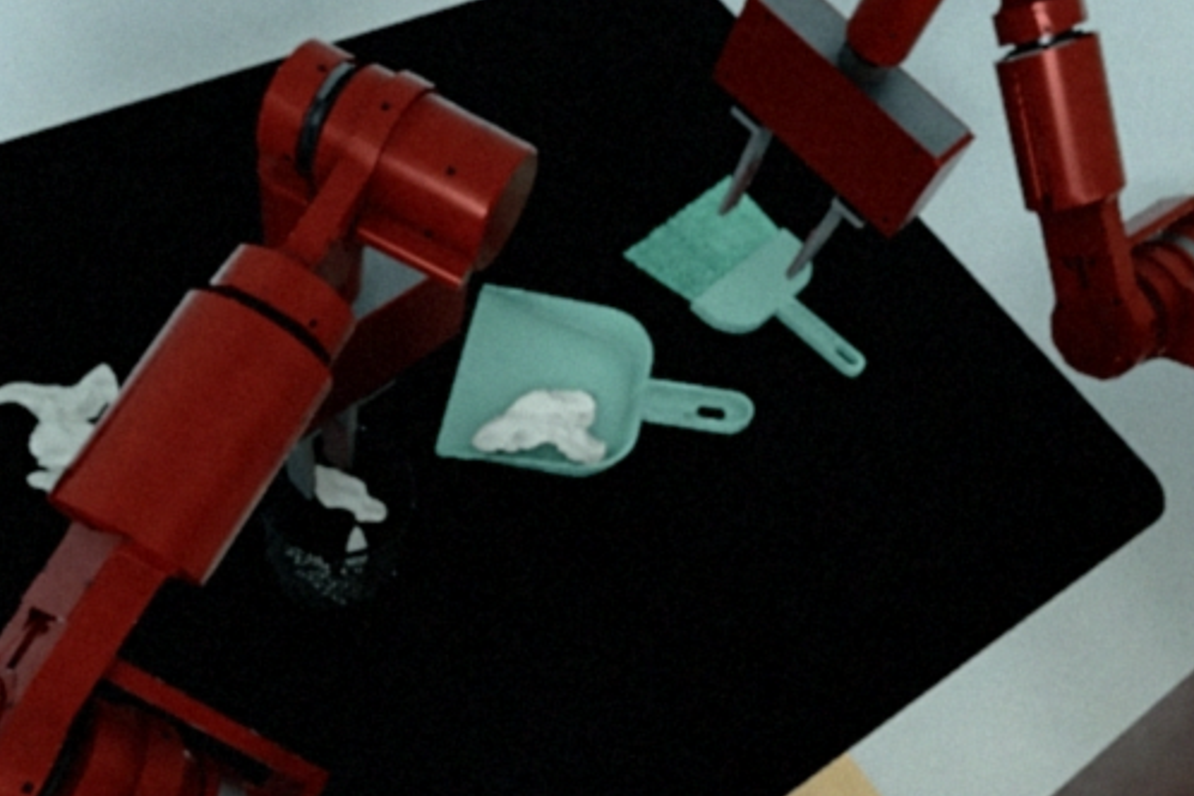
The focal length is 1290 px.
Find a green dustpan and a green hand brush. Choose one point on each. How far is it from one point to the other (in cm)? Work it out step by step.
Green dustpan: pixel (535, 351), depth ≈ 96.1 cm
Green hand brush: pixel (667, 260), depth ≈ 102.9 cm
Difference in the image plane ≈ 12.7 cm
Depth difference = 102.9 - 96.1 = 6.8 cm
Total distance = √(difference in the image plane² + depth difference²) = √(12.7² + 6.8²) = 14.4 cm
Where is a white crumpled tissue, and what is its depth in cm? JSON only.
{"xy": [521, 427], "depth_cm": 91.0}
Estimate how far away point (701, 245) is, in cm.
104.5
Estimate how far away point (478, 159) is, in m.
0.479
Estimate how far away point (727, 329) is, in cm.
101.6
